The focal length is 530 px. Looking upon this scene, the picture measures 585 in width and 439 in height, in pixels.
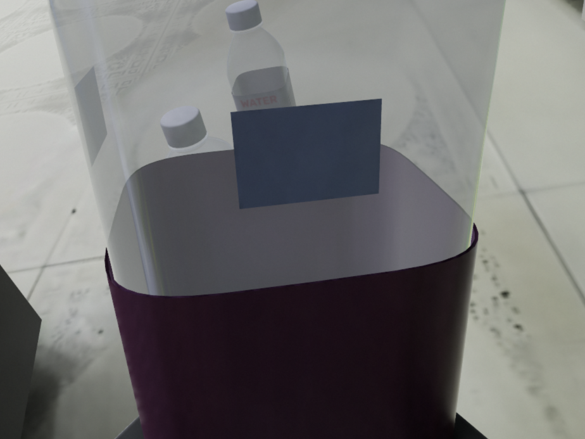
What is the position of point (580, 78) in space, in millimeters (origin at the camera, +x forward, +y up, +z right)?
(657, 171, 351)

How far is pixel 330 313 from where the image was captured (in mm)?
62

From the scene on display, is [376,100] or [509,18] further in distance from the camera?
[509,18]

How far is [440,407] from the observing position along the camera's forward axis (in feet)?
0.242

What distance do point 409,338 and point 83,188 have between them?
694mm

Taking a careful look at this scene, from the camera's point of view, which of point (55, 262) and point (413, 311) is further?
point (55, 262)

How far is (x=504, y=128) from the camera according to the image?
0.609 m

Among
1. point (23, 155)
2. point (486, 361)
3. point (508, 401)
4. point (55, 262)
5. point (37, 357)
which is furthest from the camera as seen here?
point (23, 155)

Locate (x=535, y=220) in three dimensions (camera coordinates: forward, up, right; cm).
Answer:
(48.8, -0.1, 22.0)

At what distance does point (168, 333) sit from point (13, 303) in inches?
16.15

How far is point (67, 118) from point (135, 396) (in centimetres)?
90.5

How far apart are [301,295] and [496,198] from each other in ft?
1.645

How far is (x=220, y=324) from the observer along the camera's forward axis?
0.060m

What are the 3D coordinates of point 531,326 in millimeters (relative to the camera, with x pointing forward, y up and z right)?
(404, -80, 179)

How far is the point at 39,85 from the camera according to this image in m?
1.034

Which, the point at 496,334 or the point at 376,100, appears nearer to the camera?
the point at 376,100

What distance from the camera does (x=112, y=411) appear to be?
1.375 ft

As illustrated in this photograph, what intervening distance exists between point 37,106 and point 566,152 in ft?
2.794

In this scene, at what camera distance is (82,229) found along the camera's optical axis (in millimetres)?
622

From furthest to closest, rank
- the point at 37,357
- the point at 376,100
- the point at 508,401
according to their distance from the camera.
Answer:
1. the point at 37,357
2. the point at 508,401
3. the point at 376,100

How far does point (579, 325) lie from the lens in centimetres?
39.6

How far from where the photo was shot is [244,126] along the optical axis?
5.0 cm
